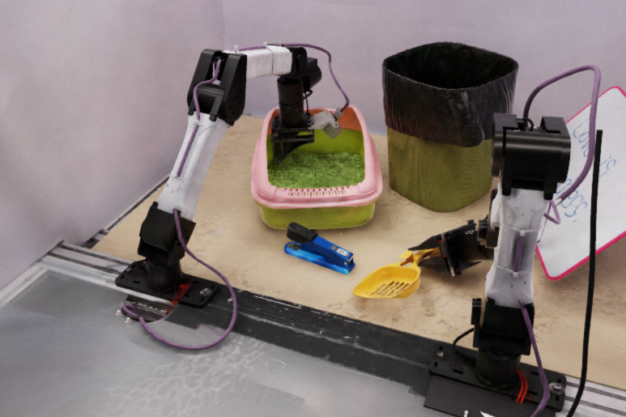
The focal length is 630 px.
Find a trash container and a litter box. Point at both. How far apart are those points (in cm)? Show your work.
Trash container: pixel (470, 88), depth ≈ 120.7 cm
Litter box: pixel (364, 211), depth ≈ 131.3 cm
Offset across the image ≈ 31.0 cm
Depth offset = 131.3 - 120.7 = 10.6 cm
Straight-line distance = √(offset across the image² + depth offset²) = √(31.0² + 10.6²) = 32.8 cm
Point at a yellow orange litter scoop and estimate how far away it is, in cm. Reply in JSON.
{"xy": [391, 276], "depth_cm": 118.6}
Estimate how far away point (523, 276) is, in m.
0.866
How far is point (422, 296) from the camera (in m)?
1.150
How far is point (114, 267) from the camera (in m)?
1.257
